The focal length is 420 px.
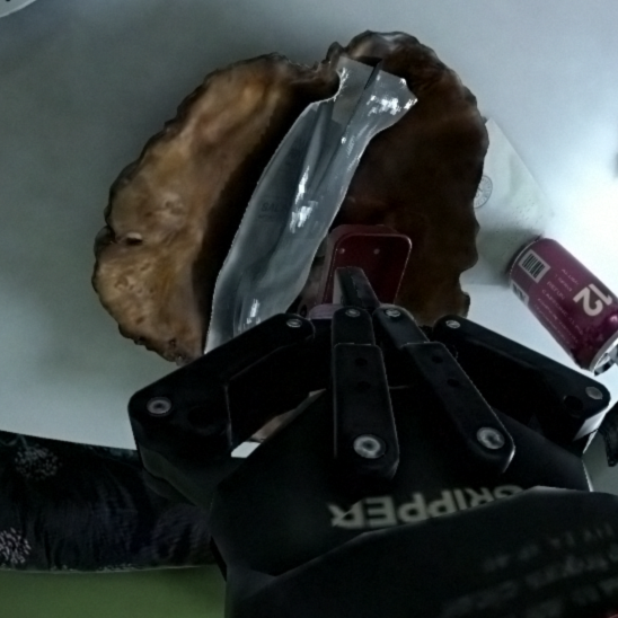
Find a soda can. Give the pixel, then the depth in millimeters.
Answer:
[553, 281], 317 millimeters

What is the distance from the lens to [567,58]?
24.1cm

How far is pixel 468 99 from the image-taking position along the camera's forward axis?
0.202 meters

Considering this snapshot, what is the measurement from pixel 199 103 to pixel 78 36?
0.084 metres

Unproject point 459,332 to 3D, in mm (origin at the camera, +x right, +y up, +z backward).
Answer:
(45, -7, -121)

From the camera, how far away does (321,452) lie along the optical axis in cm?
8.1

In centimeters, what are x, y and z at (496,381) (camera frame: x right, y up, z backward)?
(5.5, -2.1, -11.4)

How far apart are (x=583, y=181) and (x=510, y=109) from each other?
0.131 m

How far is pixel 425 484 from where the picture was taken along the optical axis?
74mm

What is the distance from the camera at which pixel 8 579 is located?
0.560m

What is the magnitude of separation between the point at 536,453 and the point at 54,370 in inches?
12.76

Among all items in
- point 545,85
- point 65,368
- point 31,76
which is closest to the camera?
point 31,76

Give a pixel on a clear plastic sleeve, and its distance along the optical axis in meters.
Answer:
(267, 276), 0.242 meters

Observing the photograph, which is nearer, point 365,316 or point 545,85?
point 365,316

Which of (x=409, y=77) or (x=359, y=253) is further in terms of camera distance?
(x=359, y=253)

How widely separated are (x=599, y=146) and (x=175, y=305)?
1.240 ft

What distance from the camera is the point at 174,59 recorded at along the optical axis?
0.183m

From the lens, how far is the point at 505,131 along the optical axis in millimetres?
270

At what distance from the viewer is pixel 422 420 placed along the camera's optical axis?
3.58 inches
